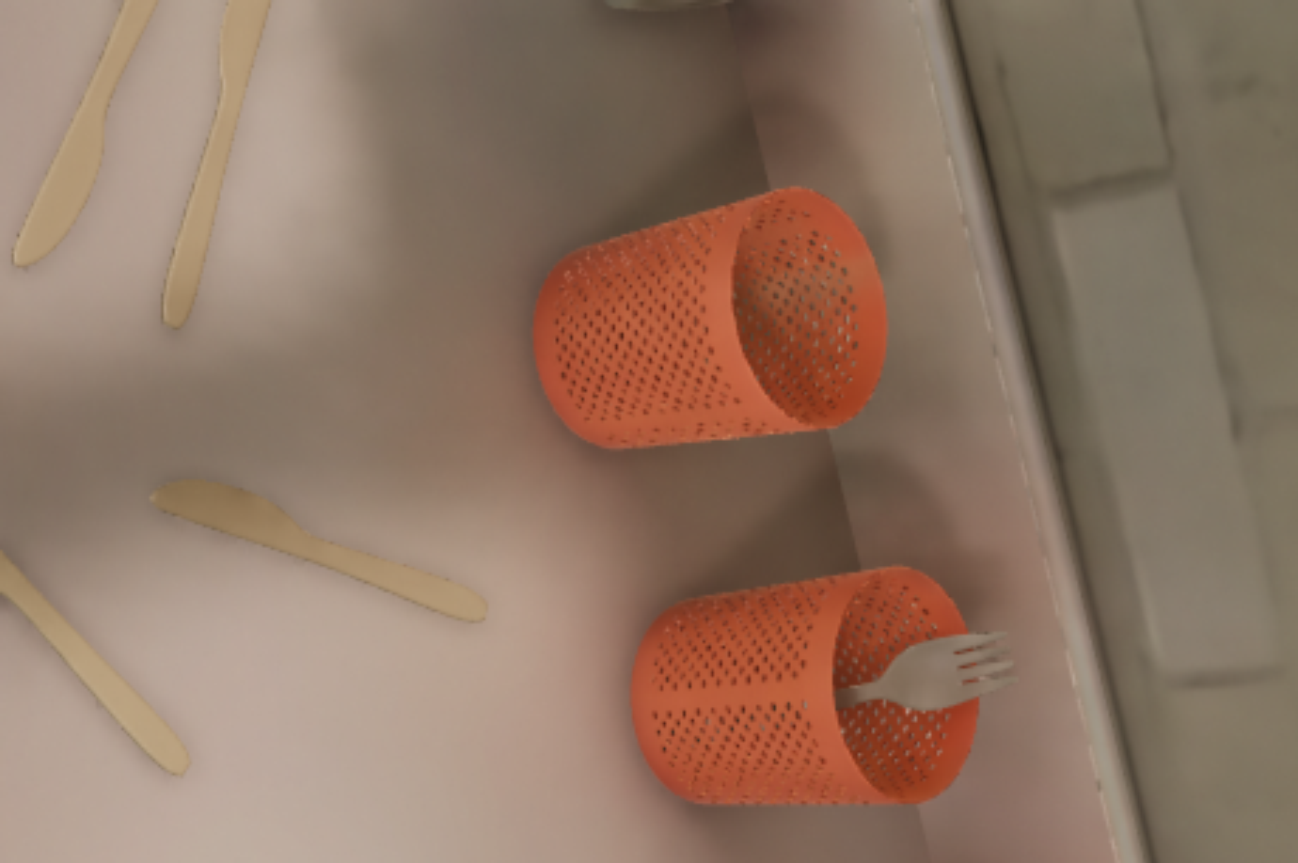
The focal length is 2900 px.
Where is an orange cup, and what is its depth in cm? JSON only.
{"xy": [732, 644], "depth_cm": 112.2}
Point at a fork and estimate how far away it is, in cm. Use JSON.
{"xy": [912, 681], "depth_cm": 114.7}
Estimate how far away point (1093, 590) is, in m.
1.23
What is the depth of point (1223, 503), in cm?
117.4
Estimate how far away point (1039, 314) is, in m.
1.21
